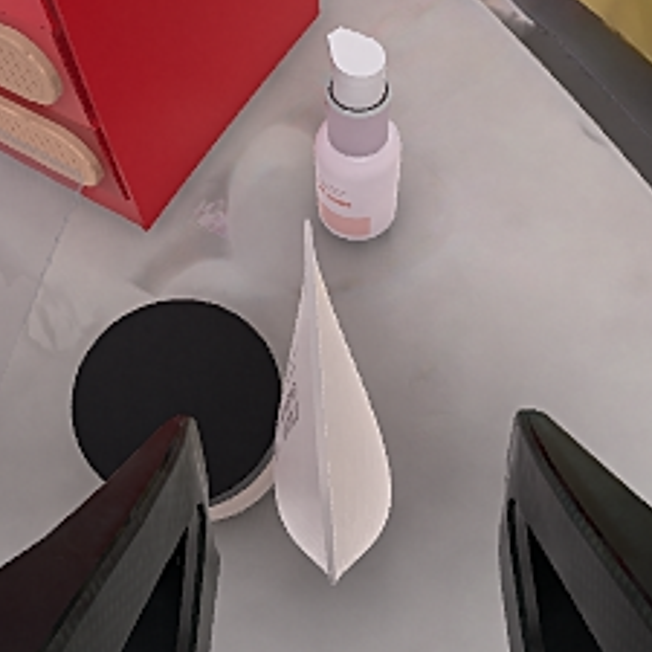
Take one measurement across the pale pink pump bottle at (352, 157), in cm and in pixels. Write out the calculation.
Real size ≈ 3.4 cm
Edge pixels: (316, 157), (399, 157)
Size in the image = 399 - 316 = 83 px
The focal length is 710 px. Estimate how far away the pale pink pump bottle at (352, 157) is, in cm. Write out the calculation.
Depth = focal length * real size / size in the image = 710 * 3.4 / 83 = 29.1 cm
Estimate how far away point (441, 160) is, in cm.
36.5
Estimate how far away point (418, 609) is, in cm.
25.4
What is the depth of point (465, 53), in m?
0.41
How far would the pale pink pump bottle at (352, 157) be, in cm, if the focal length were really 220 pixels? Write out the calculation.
Depth = focal length * real size / size in the image = 220 * 3.4 / 83 = 9.0 cm
